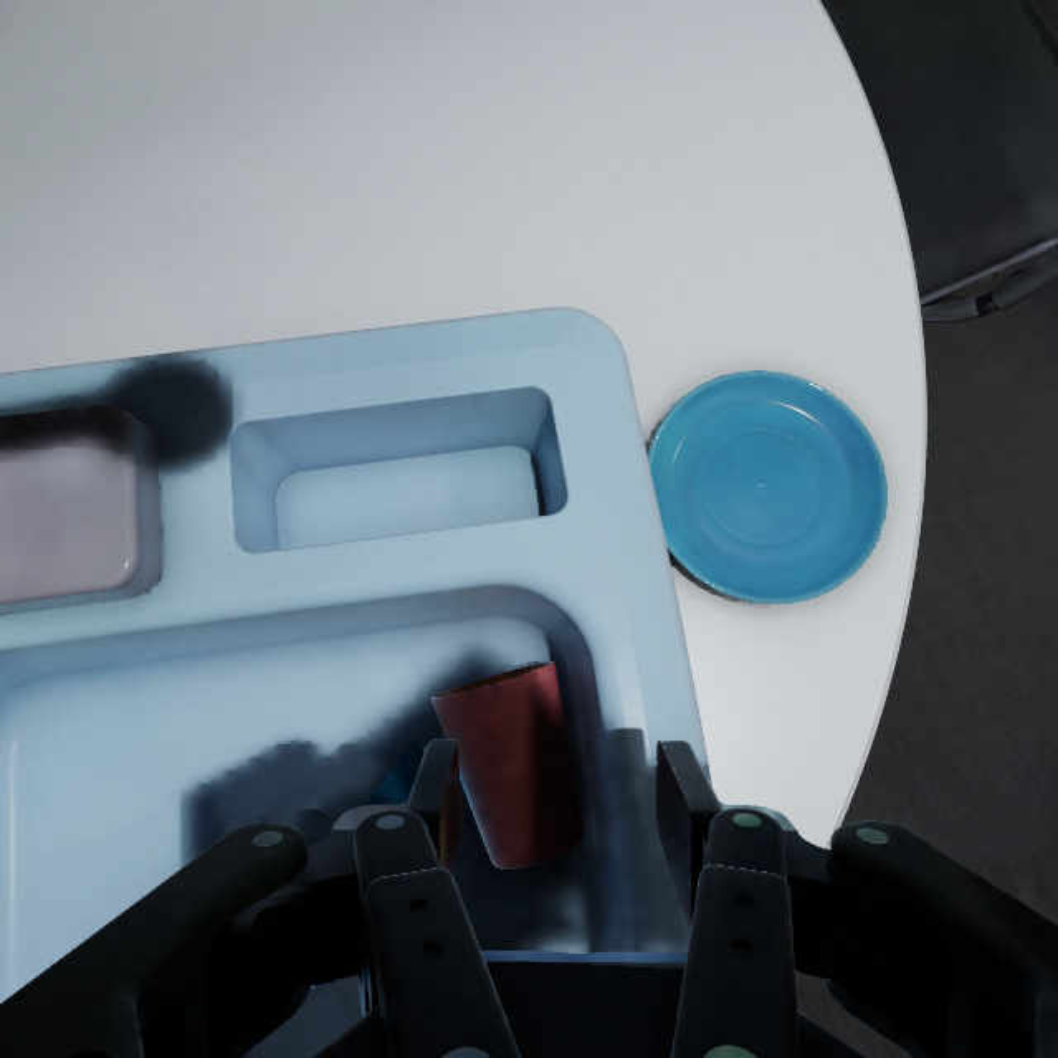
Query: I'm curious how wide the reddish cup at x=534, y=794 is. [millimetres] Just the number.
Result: 34
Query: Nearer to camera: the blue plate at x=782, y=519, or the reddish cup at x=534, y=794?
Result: reddish cup
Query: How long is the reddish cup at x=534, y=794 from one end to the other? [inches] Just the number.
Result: 2.5
